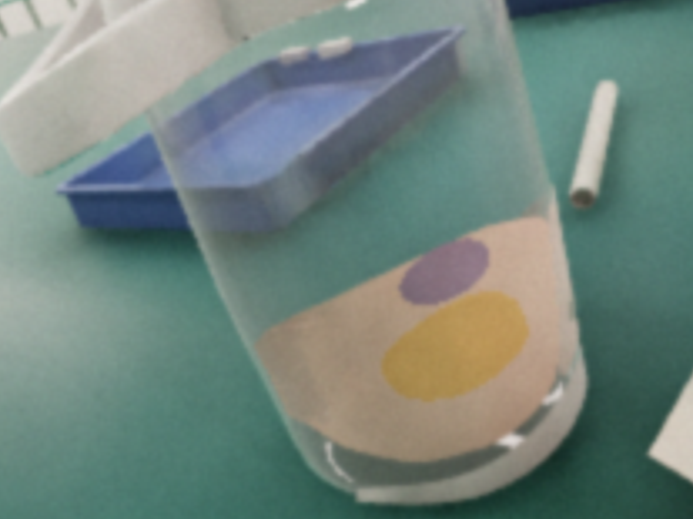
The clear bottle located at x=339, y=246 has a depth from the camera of 15.5 cm.
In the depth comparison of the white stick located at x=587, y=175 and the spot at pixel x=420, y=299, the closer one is the spot at pixel x=420, y=299.
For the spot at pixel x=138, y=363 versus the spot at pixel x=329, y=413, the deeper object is the spot at pixel x=138, y=363.
